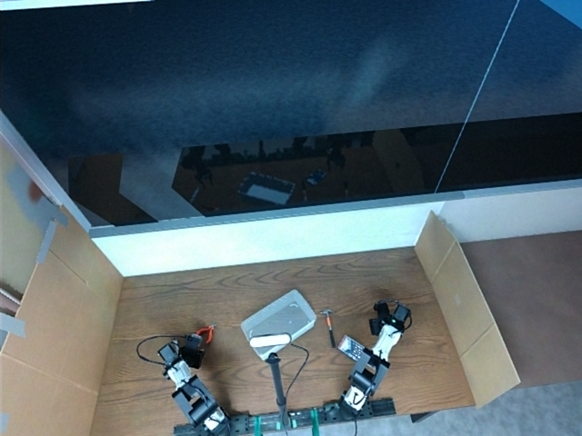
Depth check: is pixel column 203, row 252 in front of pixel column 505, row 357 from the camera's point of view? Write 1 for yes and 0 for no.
0

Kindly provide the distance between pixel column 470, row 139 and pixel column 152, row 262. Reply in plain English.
A straight line from pixel column 470, row 139 to pixel column 152, row 262 would be 1.6 m long.

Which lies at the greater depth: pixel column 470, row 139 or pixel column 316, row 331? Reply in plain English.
Given pixel column 470, row 139 and pixel column 316, row 331, the farther one from the lens is pixel column 316, row 331.

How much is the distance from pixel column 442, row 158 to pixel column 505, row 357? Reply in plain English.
Measured point to point, pixel column 442, row 158 and pixel column 505, row 357 are 0.8 m apart.

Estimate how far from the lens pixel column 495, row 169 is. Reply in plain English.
The estimated depth of pixel column 495, row 169 from the camera is 1.6 m.

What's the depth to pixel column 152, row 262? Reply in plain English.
The camera sees pixel column 152, row 262 at a depth of 1.8 m.

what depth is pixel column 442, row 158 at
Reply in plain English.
Pixel column 442, row 158 has a depth from the camera of 1.5 m.

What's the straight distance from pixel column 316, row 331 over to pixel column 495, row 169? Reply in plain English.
Taking depth into account, pixel column 316, row 331 and pixel column 495, row 169 are 1.1 m apart.

